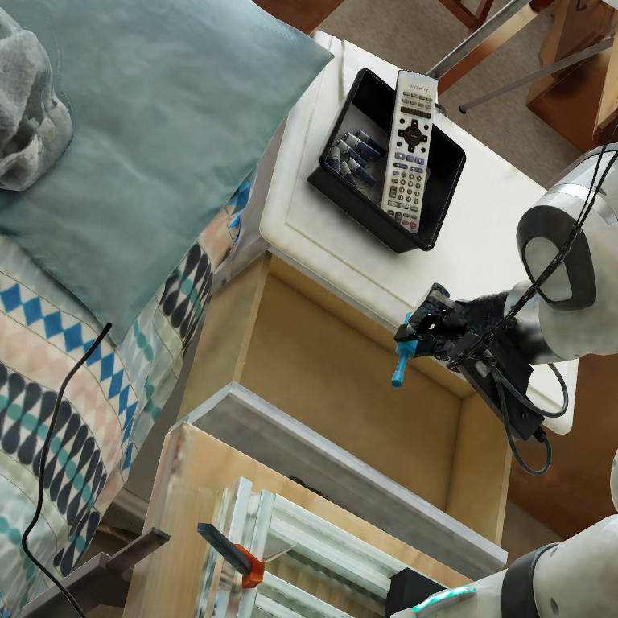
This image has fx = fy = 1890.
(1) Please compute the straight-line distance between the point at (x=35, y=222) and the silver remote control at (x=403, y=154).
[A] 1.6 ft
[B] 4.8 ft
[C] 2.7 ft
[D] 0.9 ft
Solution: [A] 1.6 ft
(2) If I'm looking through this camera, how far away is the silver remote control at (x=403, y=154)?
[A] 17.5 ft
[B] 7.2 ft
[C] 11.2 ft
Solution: [B] 7.2 ft
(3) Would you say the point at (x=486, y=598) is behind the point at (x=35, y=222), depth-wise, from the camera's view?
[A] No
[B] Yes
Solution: [A] No
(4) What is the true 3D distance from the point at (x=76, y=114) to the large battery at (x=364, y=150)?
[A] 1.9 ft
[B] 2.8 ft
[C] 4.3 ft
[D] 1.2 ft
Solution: [D] 1.2 ft
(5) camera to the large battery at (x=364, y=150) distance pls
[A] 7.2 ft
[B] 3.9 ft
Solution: [A] 7.2 ft
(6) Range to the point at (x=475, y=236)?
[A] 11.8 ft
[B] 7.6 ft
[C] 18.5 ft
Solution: [B] 7.6 ft
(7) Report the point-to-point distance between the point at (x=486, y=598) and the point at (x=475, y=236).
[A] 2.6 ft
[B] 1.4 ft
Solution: [A] 2.6 ft
